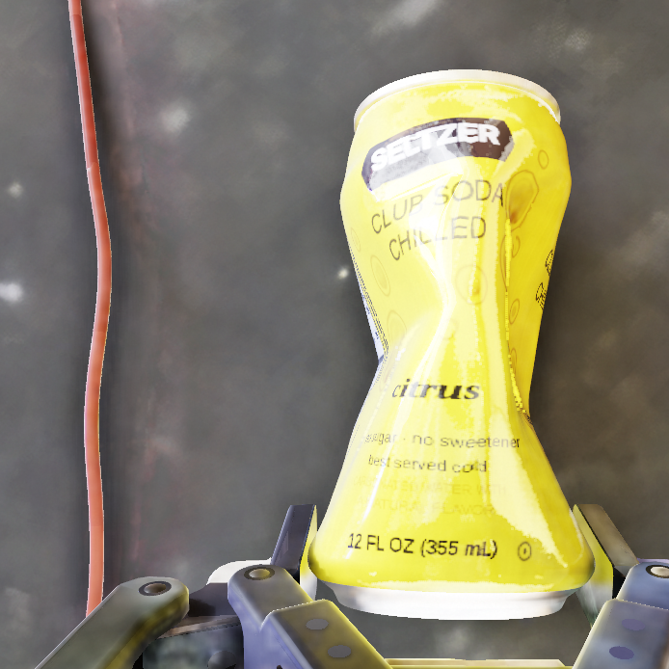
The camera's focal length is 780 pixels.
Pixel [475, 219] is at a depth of 6.1 in.
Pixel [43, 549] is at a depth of 9.0 in.
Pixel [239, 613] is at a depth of 5.8 in.
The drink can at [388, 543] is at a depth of 6.1 in.
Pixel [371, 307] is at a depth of 8.0 in.
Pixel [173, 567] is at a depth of 8.9 in.
